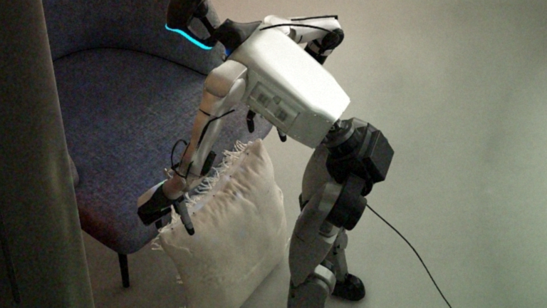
How far is the fringed pillow seen at column 251, row 240 from where the picture was taken?
1. 6.11 metres
2. 3.02 metres
3. 4.29 metres
3.

I want the one farther from the camera, the surface at column 322, row 112 or the surface at column 476, row 138.
1. the surface at column 476, row 138
2. the surface at column 322, row 112
1.

how far is the surface at column 177, row 115 from the fringed pillow seen at column 251, row 240 in real life
1. 0.28 metres
2. 0.40 metres
2.

depth of the surface at column 177, row 115
1. 16.71 metres
2. 4.39 metres
3. 8.56 metres
4. 2.25 metres
2.

Find the real distance, not the image one, between the surface at column 322, row 112 and the surface at column 528, row 104.
1. 1.43 metres
2. 0.68 metres
3. 3.03 metres
4. 6.40 metres
1.

Give me the depth of the surface at column 272, row 149.
1. 2.42 metres
2. 4.91 metres
2.

